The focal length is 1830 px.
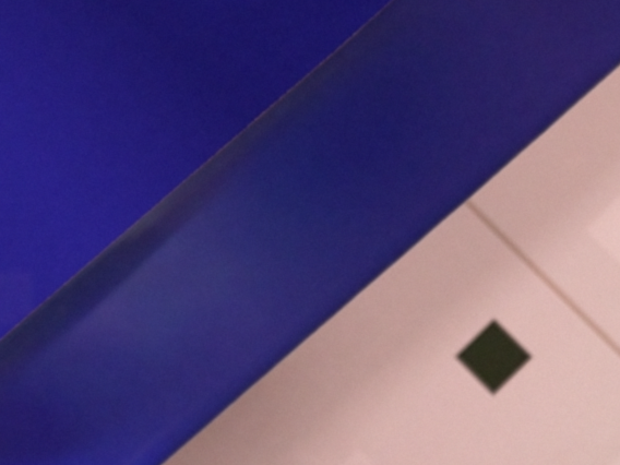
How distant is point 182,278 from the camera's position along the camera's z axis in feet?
1.705

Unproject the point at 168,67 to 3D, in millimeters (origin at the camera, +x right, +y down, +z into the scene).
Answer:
(-57, -67, 742)

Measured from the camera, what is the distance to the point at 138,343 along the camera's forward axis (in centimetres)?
51.5

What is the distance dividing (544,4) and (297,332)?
121mm

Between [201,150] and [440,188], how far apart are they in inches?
8.78

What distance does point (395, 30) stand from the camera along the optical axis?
537 millimetres

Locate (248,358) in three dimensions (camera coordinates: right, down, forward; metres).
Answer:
(-0.017, 0.035, 0.515)

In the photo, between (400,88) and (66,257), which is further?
(66,257)

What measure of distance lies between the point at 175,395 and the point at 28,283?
0.725 ft

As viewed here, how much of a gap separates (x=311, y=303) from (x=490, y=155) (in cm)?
6.8

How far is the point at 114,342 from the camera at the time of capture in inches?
20.29

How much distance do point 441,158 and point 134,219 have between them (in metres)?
0.225

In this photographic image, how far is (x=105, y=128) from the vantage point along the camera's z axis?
2.413 feet

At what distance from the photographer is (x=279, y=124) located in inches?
20.89

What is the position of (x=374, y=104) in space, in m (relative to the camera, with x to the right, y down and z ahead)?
(0.019, -0.037, 0.533)

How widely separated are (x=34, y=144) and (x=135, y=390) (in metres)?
0.242

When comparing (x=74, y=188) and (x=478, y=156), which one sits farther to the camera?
(x=74, y=188)

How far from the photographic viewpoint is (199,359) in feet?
1.688

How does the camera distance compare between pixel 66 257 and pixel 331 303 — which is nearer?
pixel 331 303

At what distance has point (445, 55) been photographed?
53.5 centimetres

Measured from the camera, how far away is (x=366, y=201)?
0.526m
